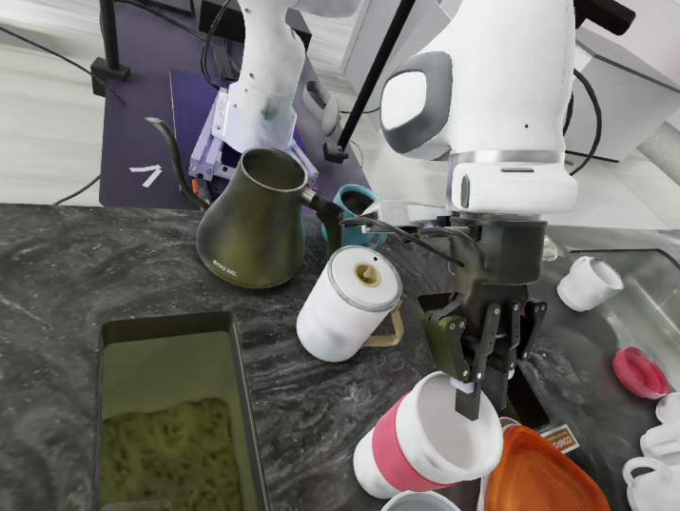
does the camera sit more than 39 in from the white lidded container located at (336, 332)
no
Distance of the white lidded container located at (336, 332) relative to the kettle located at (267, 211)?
The distance is about 6.4 in.
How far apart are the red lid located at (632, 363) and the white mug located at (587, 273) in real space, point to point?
Roughly 7.7 in in a straight line.
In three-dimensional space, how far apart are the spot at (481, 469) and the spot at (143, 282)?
16.5 in or so.
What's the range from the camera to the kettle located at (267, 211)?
17.5 in, roughly.
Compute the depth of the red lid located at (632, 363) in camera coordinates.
That's 28.3 in.
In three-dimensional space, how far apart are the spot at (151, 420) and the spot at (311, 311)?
The distance is about 29.0 in.
